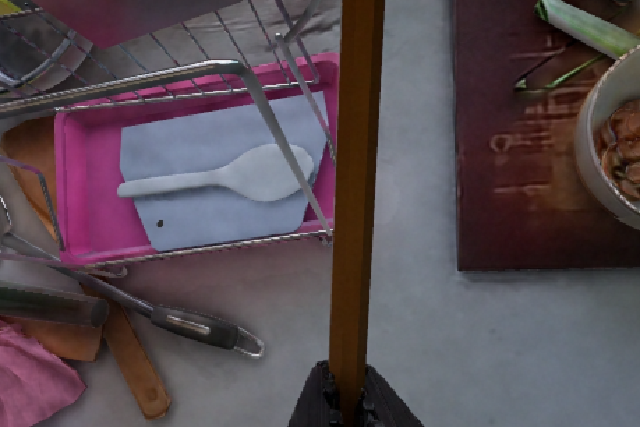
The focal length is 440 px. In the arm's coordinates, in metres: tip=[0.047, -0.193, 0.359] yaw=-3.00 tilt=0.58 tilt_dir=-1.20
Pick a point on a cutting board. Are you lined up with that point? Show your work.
Cutting board: at (183, 208)
Going straight down, the gripper lands at: (367, 307)
Offset right in the picture: about -0.153 m
Offset up in the picture: about 0.083 m
Picture right, in the arm's axes = (cos(yaw), sin(yaw)) = (cos(-3.00), sin(-3.00)) = (-0.990, -0.141)
Picture up, in the arm's axes = (-sin(yaw), cos(yaw)) = (0.141, -0.990)
Move = offset right * picture right + offset up * picture up = -0.153 * (-0.990, -0.141) + 0.083 * (0.141, -0.990) = (0.163, -0.061) m
Goal = tip + move = (0.047, -0.193) + (0.163, -0.061) = (0.210, -0.254) m
Length of the move = sqrt(0.163^2 + (-0.061)^2) = 0.174 m
Lined up (within 0.02 m)? 0.174 >= 0.02, so no
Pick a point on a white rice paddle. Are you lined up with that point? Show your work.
White rice paddle: at (261, 182)
Going straight down, the gripper lands at: (367, 307)
Offset right in the picture: about -0.084 m
Offset up in the picture: about 0.103 m
Picture right, in the arm's axes = (cos(yaw), sin(yaw)) = (cos(-3.00), sin(-3.00)) = (-0.990, -0.141)
Picture up, in the arm's axes = (-sin(yaw), cos(yaw)) = (0.141, -0.990)
Move = offset right * picture right + offset up * picture up = -0.084 * (-0.990, -0.141) + 0.103 * (0.141, -0.990) = (0.098, -0.090) m
Goal = tip + move = (0.047, -0.193) + (0.098, -0.090) = (0.145, -0.283) m
Length of the move = sqrt(0.098^2 + (-0.090)^2) = 0.133 m
Lined up (within 0.02 m)? 0.133 >= 0.02, so no
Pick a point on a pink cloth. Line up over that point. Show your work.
Pink cloth: at (28, 390)
Going straight down, the gripper lands at: (367, 307)
Offset right in the picture: about -0.307 m
Offset up in the picture: about -0.075 m
Picture right, in the arm's axes = (cos(yaw), sin(yaw)) = (cos(-3.00), sin(-3.00)) = (-0.990, -0.141)
Picture up, in the arm's axes = (-sin(yaw), cos(yaw)) = (0.141, -0.990)
Move = offset right * picture right + offset up * picture up = -0.307 * (-0.990, -0.141) + (-0.075) * (0.141, -0.990) = (0.293, 0.118) m
Goal = tip + move = (0.047, -0.193) + (0.293, 0.118) = (0.340, -0.075) m
Length of the move = sqrt(0.293^2 + 0.118^2) = 0.316 m
Lined up already (within 0.02 m)? 0.316 >= 0.02, so no
